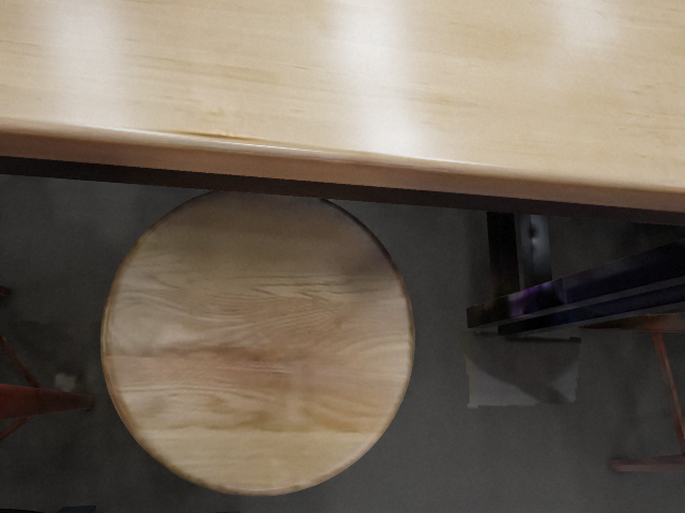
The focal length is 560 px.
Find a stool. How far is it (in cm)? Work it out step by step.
Pixel: (294, 331)
Edge pixels: (100, 333), (414, 357)
Apparent size = √((414 - 100)² + (357 - 333)²) = 315 px
Actual size ≈ 32.9 cm
Depth = focal length · actual size / apparent size = 560 · 32.9 / 315 = 58.5 cm
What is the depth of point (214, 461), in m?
0.556
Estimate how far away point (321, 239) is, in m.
0.635
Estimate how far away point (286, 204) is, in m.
0.635
